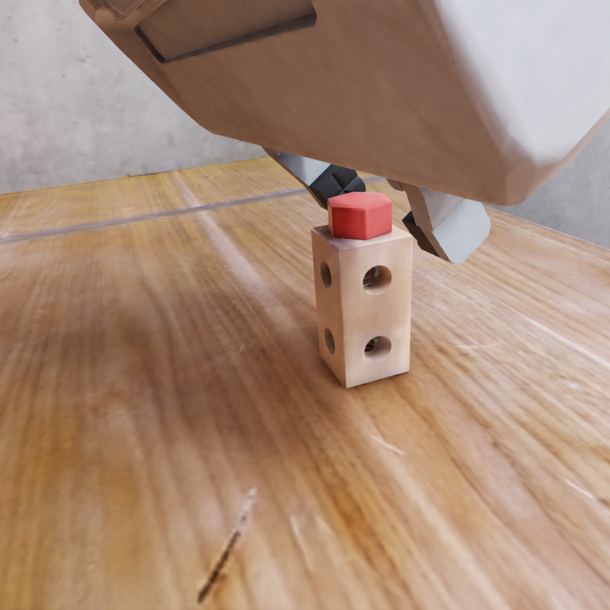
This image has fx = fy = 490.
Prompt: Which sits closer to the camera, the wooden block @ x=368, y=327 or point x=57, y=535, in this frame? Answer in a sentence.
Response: Comparing the wooden block @ x=368, y=327 with point x=57, y=535, the nearer to the camera is point x=57, y=535.

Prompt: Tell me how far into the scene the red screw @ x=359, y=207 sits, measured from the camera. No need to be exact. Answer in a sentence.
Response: From the viewpoint of this photo, the red screw @ x=359, y=207 is 7 in away.

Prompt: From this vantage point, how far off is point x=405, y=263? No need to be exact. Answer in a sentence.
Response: The distance between the lens and point x=405, y=263 is 7 in.

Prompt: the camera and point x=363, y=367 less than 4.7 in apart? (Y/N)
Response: N

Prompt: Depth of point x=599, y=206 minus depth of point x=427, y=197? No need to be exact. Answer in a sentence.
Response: The difference in camera distance, point x=599, y=206 minus point x=427, y=197, is 32 in.

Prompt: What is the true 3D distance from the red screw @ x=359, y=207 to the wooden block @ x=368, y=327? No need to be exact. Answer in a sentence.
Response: The segment joining the red screw @ x=359, y=207 and the wooden block @ x=368, y=327 has a length of 2 in.

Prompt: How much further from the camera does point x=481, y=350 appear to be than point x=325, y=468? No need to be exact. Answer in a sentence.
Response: Compared with point x=325, y=468, point x=481, y=350 is farther from the lens by 2 in.

